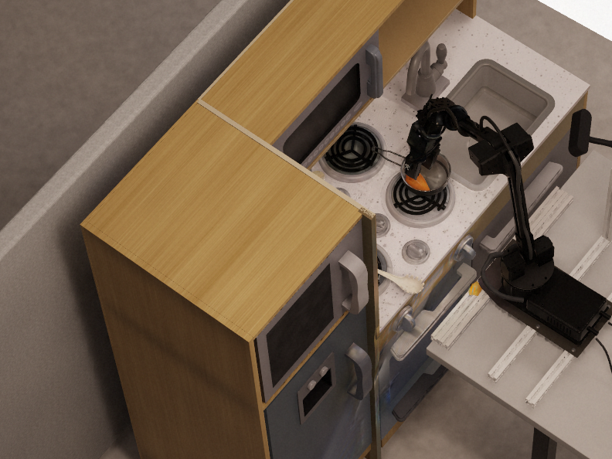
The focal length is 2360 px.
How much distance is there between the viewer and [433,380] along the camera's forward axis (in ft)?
15.795

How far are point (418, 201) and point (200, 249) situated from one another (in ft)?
2.176

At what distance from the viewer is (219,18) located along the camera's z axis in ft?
13.998

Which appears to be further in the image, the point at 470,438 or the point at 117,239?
the point at 470,438

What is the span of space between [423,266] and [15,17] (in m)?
1.506

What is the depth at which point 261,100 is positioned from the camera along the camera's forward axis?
4.141m

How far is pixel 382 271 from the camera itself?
14.591 ft

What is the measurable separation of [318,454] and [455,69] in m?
0.811

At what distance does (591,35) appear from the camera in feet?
17.851

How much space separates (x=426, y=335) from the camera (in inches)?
186.53

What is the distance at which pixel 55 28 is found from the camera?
18.100 feet

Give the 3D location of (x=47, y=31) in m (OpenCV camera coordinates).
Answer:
(-0.604, -0.463, 5.513)

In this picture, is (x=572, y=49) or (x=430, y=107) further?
(x=572, y=49)

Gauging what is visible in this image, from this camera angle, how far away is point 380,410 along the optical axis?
15.486 ft

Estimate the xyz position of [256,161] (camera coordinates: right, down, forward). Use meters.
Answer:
(-0.085, -0.118, 4.081)

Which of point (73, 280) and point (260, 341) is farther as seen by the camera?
point (73, 280)

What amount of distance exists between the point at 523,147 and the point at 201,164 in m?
0.566
